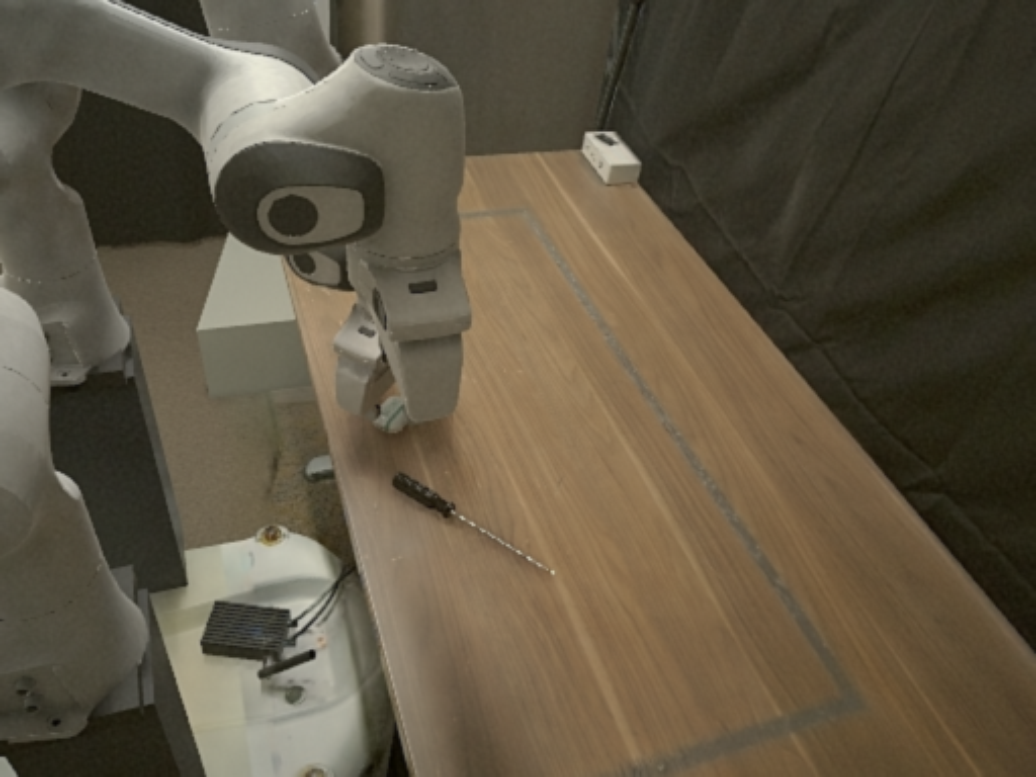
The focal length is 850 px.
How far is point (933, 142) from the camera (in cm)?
110.2
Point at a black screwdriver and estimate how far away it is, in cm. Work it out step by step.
Location: (446, 506)
Endpoints: (394, 477), (554, 573)
Size in the image = √((554 - 394)² + (573 - 477)²) = 187 px
True size ≈ 23.5 cm
Depth = focal length · true size / size in the image = 850 · 23.5 / 187 = 106.8 cm
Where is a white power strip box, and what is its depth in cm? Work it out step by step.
Location: (599, 152)
Endpoints: (594, 169), (626, 145)
Size in the image = √((626 - 594)² + (169 - 145)²) = 40 px
True size ≈ 8.2 cm
Depth = focal length · true size / size in the image = 850 · 8.2 / 40 = 174.2 cm
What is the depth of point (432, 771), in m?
0.831
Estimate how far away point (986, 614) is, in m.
1.046
